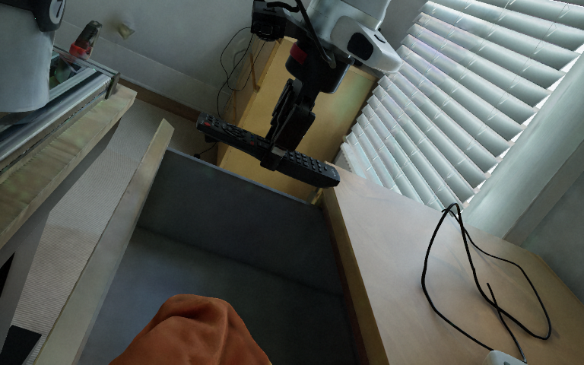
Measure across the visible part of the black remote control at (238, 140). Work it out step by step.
Actual size: about 9.5 cm
Edges: (196, 123), (265, 152)
Apparent size = sqrt((265 - 196)^2 + (152 - 123)^2) = 75 px
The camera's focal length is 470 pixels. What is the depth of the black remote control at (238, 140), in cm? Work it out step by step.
Depth = focal length * actual size / apparent size = 470 * 9.5 / 75 = 59.5 cm
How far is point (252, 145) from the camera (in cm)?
61.0
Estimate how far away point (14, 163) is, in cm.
47.3
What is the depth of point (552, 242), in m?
0.934
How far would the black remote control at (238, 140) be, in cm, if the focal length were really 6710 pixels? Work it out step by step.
Depth = focal length * actual size / apparent size = 6710 * 9.5 / 75 = 849.9 cm
